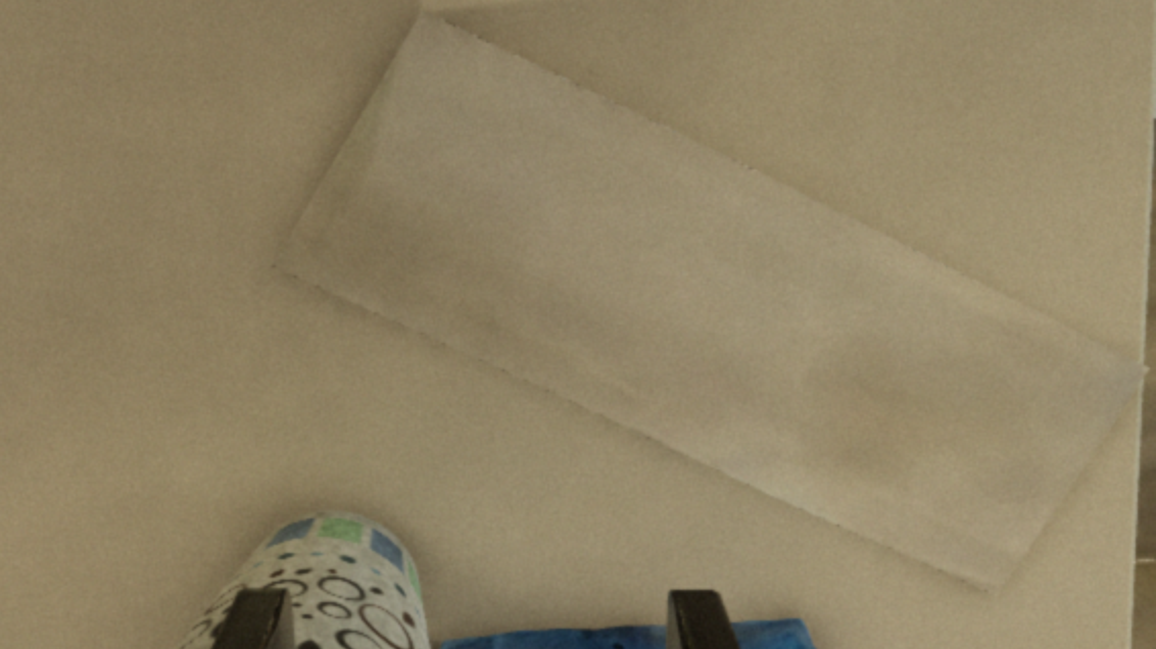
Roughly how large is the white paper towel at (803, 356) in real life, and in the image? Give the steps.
True span ≈ 23.5 cm
Edges: (347, 138), (1071, 485)
Span in pixels = √((1071 − 347)² + (485 − 138)²) = 803 px
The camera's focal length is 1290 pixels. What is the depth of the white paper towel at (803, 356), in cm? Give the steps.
Depth = focal length × true span / span in pixels = 1290 × 23.5 / 803 = 37.8 cm
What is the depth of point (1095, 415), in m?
0.375
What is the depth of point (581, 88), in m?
0.346
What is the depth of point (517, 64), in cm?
34.3
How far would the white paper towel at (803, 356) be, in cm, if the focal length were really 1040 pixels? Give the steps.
Depth = focal length × true span / span in pixels = 1040 × 23.5 / 803 = 30.4 cm
